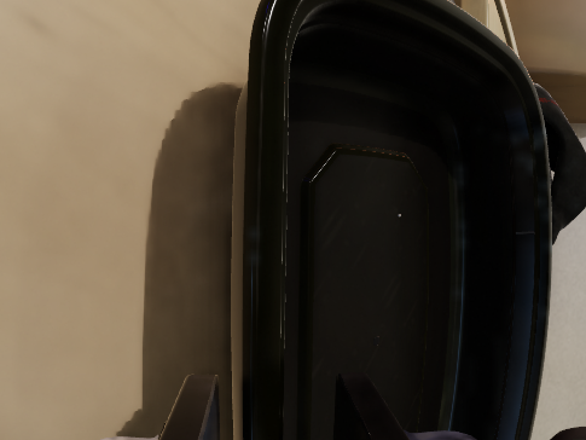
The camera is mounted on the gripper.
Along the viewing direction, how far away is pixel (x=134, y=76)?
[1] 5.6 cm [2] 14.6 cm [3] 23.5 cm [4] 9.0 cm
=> 4
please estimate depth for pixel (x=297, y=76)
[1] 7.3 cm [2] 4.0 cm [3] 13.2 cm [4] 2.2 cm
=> 3
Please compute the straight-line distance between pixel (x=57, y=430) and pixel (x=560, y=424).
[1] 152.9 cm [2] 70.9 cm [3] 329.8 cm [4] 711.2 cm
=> 2
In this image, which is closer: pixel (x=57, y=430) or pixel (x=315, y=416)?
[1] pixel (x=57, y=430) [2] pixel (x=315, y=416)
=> 1
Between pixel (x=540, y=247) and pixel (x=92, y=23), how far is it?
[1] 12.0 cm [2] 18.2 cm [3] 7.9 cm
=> 2
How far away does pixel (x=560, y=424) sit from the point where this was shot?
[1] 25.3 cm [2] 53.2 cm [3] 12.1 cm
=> 2
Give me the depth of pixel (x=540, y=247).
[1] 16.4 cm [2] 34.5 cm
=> 1
